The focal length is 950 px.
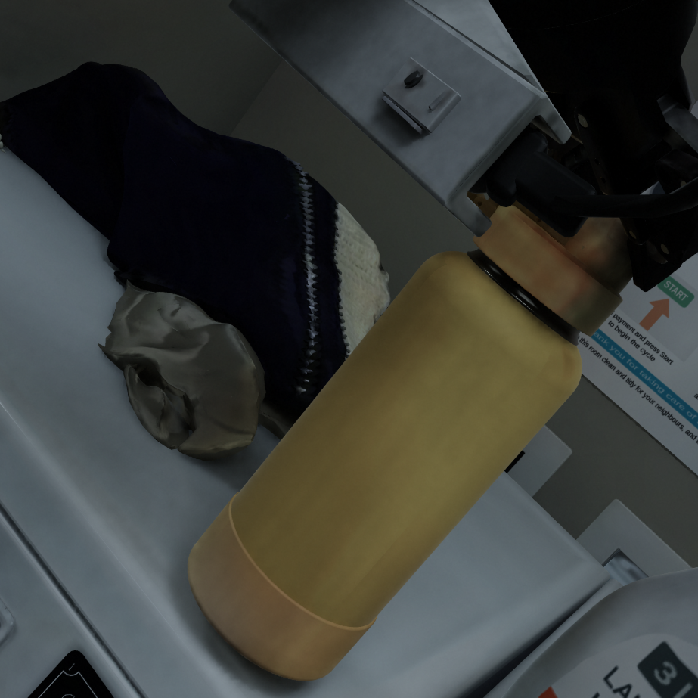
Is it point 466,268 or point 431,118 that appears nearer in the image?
point 431,118

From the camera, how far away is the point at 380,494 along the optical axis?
16.36 inches

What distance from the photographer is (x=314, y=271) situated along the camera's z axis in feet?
2.432

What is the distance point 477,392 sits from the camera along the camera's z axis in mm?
401

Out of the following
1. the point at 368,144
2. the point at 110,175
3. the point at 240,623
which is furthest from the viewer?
the point at 368,144

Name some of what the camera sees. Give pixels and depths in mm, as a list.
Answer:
- navy blue cloth (179, 237): 765 mm
- yellow water bottle (298, 594): 430 mm
- grey beige cloth (178, 382): 636 mm

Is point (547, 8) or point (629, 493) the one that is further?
point (629, 493)

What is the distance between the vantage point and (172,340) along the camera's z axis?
67.7cm

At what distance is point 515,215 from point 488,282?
0.101 ft

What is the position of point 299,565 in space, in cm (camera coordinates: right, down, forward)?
(-2.2, 9.7, 42.8)

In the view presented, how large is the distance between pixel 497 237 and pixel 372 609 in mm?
183

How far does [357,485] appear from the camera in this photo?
417 mm

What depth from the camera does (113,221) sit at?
0.861 meters

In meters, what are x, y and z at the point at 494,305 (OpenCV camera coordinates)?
(0.061, -0.018, 0.398)

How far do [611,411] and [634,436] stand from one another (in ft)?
0.129

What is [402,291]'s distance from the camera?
0.435 metres

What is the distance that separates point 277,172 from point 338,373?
40.0 centimetres

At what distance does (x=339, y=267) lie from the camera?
2.559ft
